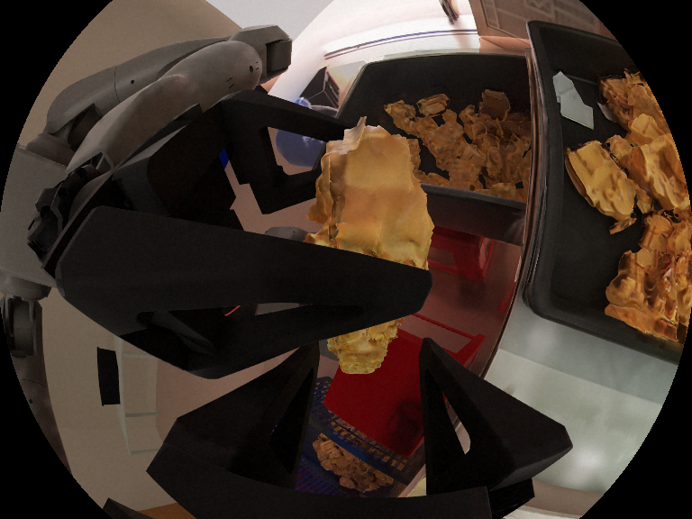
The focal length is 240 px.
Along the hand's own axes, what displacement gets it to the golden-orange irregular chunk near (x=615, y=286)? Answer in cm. 23.4 to the right, 1.2 up, 3.8 forward
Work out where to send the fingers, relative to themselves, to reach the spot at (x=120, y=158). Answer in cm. 16.4 to the left, 10.3 up, 2.2 forward
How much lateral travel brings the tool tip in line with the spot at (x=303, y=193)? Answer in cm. 3.6 to the left
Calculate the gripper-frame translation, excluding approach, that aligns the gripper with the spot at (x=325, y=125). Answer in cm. 2.1 to the left, 9.6 up
